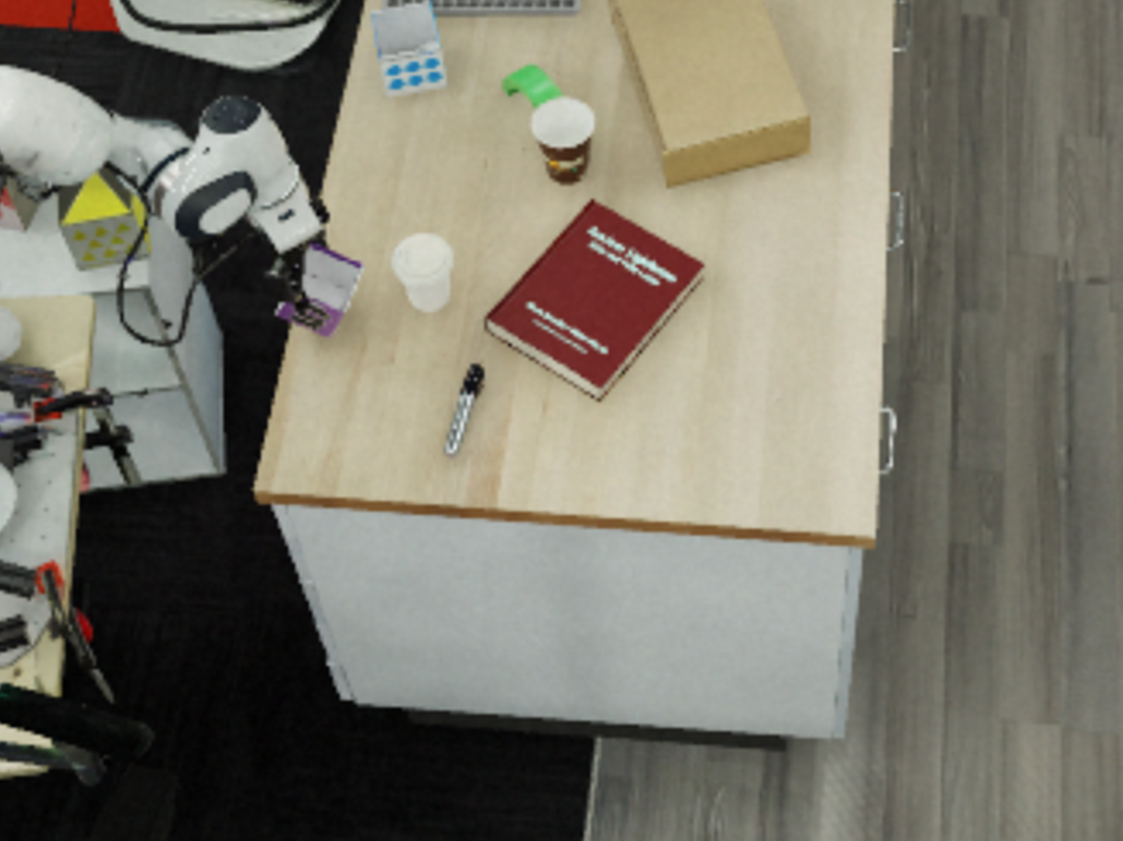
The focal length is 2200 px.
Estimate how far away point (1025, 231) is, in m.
4.155
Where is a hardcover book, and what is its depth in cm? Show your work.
Location: (561, 303)
Edge pixels: (539, 363), (648, 233)
Size in the image = sqrt((648 - 539)**2 + (363 - 233)**2) = 170 px
Physical size ~ 24.4 cm
Distance = focal length * physical size / size in the image = 2200 * 24.4 / 170 = 315.8 cm
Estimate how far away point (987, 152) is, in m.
4.263
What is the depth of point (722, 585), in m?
3.056
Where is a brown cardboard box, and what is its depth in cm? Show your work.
Location: (753, 118)
Edge pixels: (635, 95), (782, 46)
Size in the image = sqrt((782 - 635)**2 + (95 - 46)**2) = 155 px
Physical size ~ 22.4 cm
Distance = focal length * physical size / size in the image = 2200 * 22.4 / 155 = 317.9 cm
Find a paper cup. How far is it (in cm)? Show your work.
Location: (551, 125)
Edge pixels: (563, 96), (563, 185)
Size in the image = 185 - 96 = 89 px
Physical size ~ 12.6 cm
Distance = focal length * physical size / size in the image = 2200 * 12.6 / 89 = 311.5 cm
